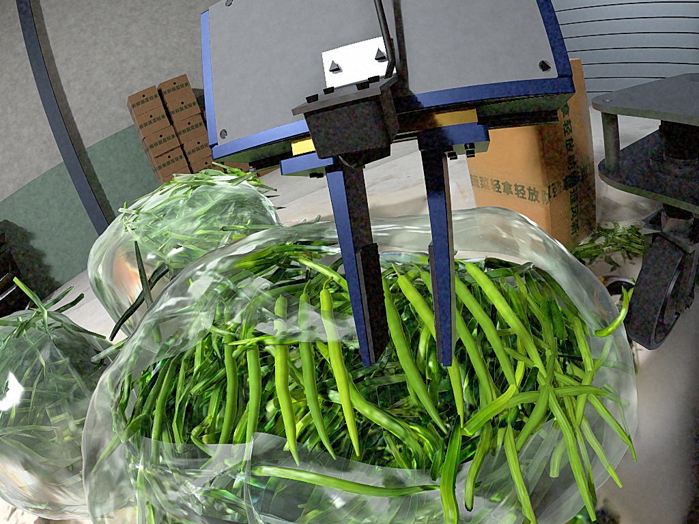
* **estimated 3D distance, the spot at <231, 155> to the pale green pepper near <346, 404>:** 22.1 centimeters
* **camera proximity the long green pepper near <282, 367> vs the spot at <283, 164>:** the spot at <283, 164>
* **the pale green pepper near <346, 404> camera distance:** 28.3 centimeters
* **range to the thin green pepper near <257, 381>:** 30.8 centimeters
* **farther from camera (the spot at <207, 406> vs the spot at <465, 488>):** the spot at <207, 406>
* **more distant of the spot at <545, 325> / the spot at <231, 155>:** the spot at <545, 325>
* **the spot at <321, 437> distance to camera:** 26.2 centimeters
